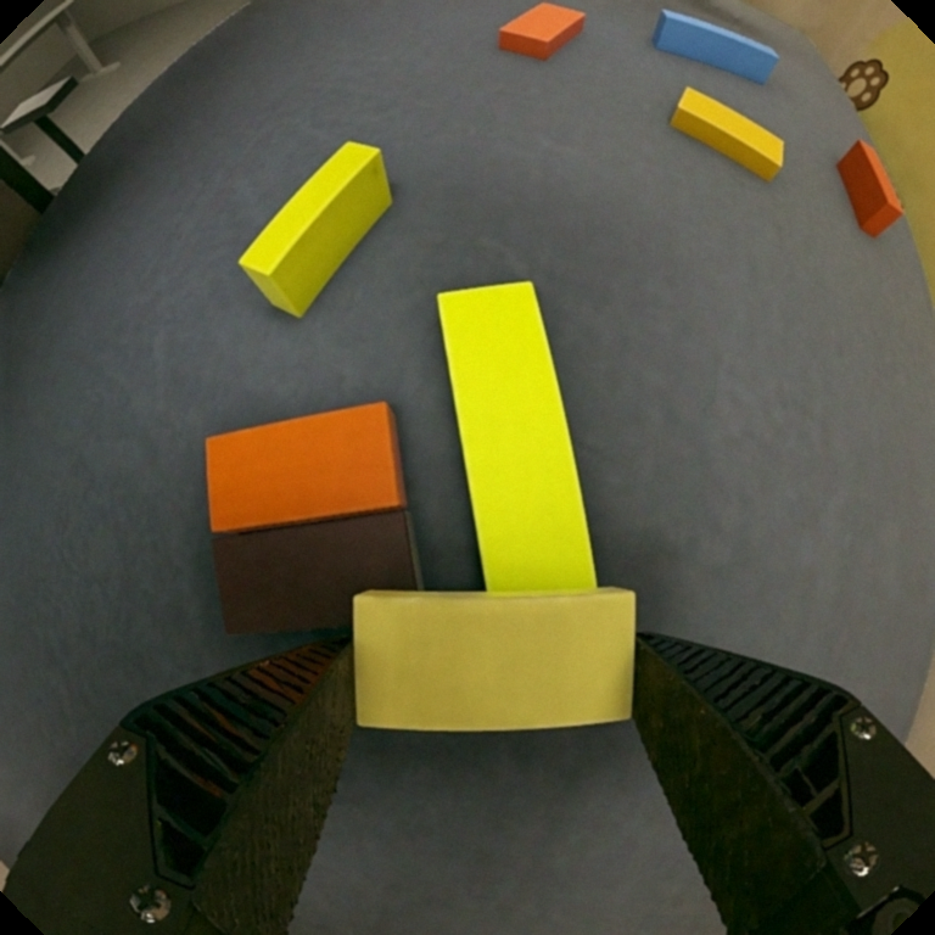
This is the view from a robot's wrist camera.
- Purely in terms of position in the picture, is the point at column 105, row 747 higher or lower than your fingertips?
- In the picture, the point at column 105, row 747 appears lower than the fingertips.
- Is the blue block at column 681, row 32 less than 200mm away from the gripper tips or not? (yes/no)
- No.
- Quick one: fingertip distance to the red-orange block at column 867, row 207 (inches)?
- 11.1in, roughly.
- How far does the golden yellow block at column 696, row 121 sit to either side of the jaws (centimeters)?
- Just about 10.2cm right.
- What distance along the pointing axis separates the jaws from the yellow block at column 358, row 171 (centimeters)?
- Roughly 4.1cm ahead of the tips.
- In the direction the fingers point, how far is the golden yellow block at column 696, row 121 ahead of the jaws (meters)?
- That'd be 0.081m.
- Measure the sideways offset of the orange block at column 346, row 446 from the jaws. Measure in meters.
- 0.038m left.
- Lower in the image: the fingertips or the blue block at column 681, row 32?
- In the image, the fingertips appear lower than the blue block at column 681, row 32.
